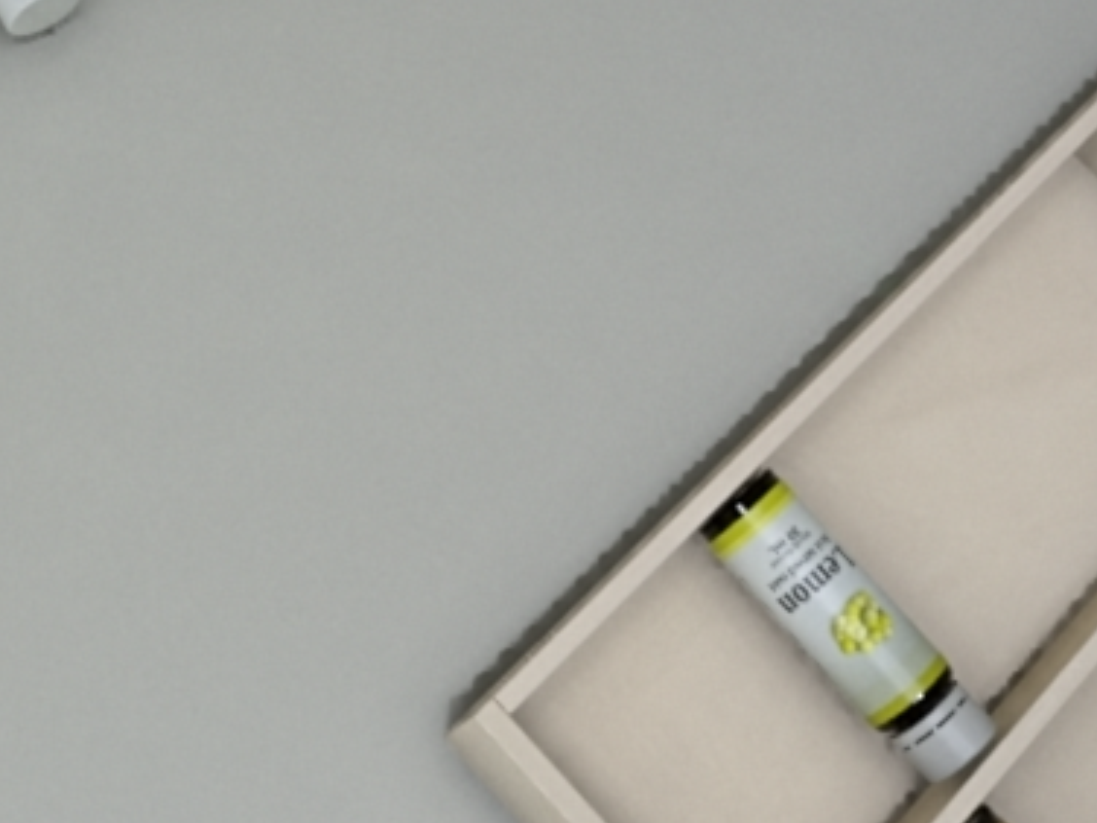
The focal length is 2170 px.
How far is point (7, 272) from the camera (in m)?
0.519
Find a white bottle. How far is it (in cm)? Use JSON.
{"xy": [876, 626], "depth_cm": 49.6}
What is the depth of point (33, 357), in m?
0.511
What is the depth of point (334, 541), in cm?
50.7
